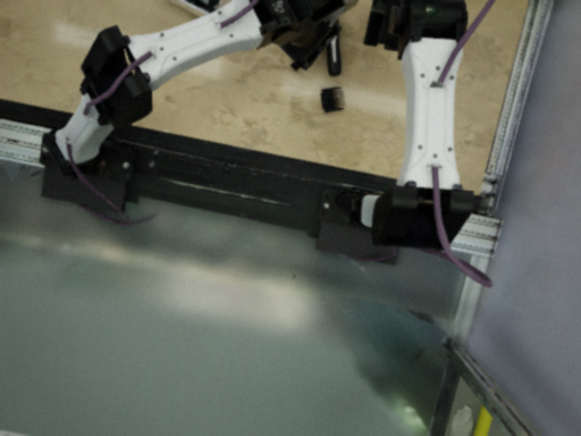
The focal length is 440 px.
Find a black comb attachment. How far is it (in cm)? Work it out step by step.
Pixel: (327, 99)
Edges: (330, 87), (334, 111)
Size in the image = √((334 - 330)² + (111 - 87)²) = 24 px
Physical size ≈ 4.9 cm
Depth = focal length × physical size / size in the image = 440 × 4.9 / 24 = 89.8 cm
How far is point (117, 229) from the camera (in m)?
0.974
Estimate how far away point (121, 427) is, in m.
1.036
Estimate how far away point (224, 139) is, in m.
0.950
